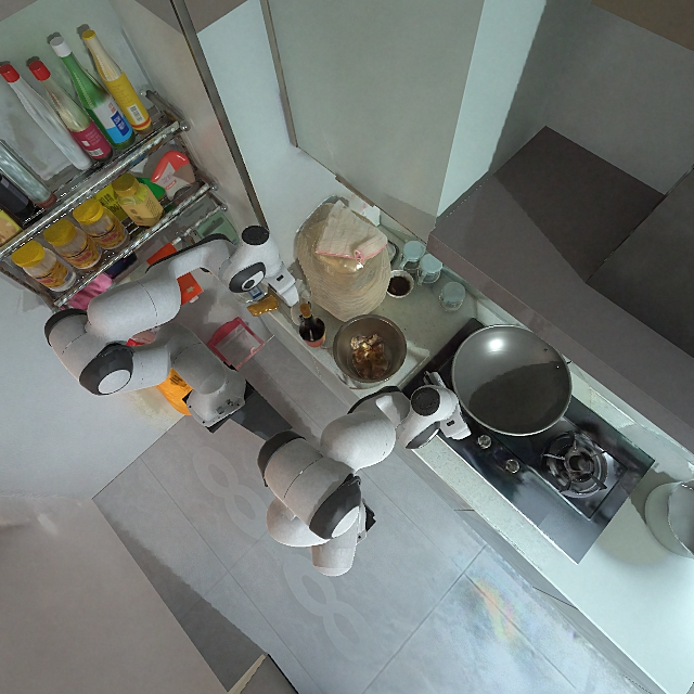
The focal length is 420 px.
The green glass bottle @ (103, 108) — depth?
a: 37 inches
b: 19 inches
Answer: a
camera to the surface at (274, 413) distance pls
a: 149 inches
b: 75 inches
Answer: b
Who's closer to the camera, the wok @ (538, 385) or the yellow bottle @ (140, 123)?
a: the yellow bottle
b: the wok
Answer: a
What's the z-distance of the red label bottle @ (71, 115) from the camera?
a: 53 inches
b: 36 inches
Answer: b
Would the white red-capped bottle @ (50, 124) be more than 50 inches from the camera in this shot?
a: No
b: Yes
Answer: a
